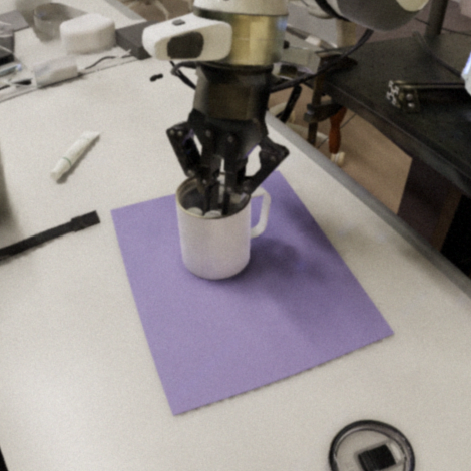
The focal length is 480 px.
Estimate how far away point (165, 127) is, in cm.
80.2
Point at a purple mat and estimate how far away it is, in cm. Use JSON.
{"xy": [246, 323], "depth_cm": 53.6}
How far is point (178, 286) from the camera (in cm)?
56.2
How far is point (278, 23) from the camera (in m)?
0.391
